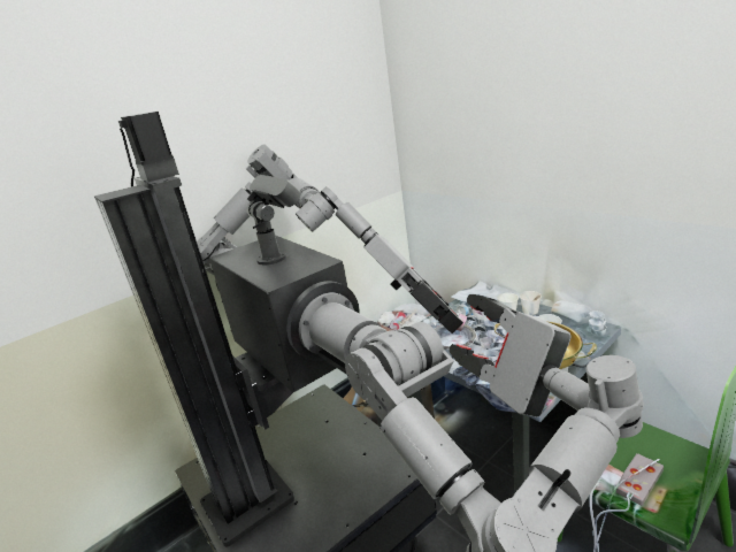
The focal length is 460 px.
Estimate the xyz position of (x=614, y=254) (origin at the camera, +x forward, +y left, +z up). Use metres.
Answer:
(1.376, -0.736, 0.063)

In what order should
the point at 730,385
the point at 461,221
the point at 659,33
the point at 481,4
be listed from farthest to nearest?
the point at 461,221
the point at 481,4
the point at 659,33
the point at 730,385

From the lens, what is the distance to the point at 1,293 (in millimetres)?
1111

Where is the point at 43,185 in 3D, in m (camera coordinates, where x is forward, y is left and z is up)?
(1.120, 0.789, 0.219)

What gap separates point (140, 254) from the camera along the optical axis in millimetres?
838

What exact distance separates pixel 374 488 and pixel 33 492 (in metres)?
0.93

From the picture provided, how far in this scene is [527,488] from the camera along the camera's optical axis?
1.897 ft

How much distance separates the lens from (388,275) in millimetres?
2000

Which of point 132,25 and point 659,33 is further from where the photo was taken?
point 132,25

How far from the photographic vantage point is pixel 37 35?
1.05 meters

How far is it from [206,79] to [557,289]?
128.4 cm

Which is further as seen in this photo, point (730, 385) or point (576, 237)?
point (576, 237)

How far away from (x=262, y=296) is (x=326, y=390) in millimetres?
724

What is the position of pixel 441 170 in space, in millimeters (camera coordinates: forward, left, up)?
(1745, -276, 398)

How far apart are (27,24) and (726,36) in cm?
155.1

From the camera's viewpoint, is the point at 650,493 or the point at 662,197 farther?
the point at 662,197

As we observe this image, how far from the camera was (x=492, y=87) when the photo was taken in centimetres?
146.2

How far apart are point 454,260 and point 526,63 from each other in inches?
30.26

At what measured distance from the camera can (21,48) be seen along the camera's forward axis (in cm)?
103.9

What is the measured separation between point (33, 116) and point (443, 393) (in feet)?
5.68

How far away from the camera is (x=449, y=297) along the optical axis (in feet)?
6.48

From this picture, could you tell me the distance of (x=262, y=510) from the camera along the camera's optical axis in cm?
112.8

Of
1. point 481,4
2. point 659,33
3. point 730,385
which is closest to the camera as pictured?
point 730,385
